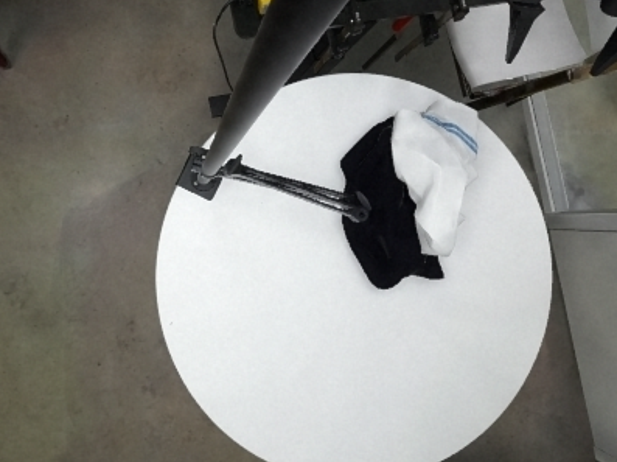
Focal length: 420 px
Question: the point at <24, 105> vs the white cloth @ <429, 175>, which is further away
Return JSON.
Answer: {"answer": "point at <24, 105>"}

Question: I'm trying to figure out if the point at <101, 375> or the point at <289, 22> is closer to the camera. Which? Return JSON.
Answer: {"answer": "point at <289, 22>"}

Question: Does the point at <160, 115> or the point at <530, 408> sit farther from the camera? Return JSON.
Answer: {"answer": "point at <530, 408>"}

